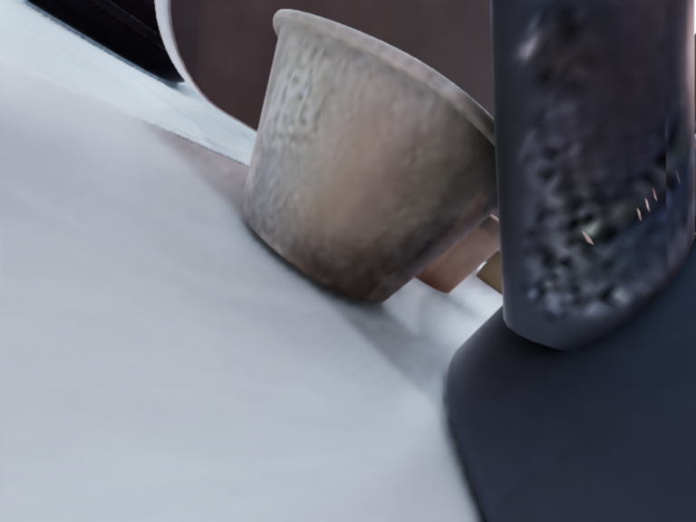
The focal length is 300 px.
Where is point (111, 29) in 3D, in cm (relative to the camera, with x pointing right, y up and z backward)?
(-19.2, 18.8, -24.3)

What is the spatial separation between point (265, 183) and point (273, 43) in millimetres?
92

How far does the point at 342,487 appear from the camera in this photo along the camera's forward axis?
1.35 inches

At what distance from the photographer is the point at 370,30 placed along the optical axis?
155mm

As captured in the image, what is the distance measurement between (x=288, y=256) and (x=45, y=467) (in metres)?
0.06

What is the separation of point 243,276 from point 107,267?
2.3 centimetres

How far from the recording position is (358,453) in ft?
0.13

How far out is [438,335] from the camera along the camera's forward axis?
101mm

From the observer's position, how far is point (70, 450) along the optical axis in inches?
0.94

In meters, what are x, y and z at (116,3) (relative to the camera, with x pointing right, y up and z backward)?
(-0.182, 0.203, -0.236)

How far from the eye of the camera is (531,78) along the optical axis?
4.0cm

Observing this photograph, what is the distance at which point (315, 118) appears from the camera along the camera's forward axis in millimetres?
67

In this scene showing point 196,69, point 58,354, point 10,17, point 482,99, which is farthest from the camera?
point 482,99

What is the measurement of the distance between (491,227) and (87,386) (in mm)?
154

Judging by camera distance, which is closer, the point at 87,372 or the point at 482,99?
the point at 87,372

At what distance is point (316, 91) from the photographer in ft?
0.22

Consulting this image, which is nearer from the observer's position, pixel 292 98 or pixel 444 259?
pixel 292 98
